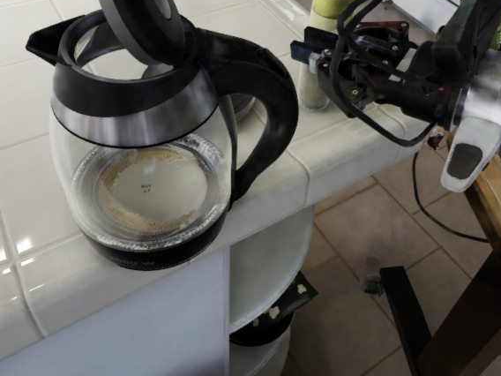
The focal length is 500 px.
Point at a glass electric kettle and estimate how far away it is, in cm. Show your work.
Pixel: (126, 77)
Edges: (33, 32), (240, 196)
Span in pixels = √((240 − 33)² + (196 − 32)²) = 264 px
Physical span ≈ 24.2 cm
Distance = focal length × physical span ÷ span in pixels = 500 × 24.2 ÷ 264 = 45.8 cm
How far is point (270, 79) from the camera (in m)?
0.404
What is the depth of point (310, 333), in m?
1.371
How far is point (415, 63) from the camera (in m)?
0.441
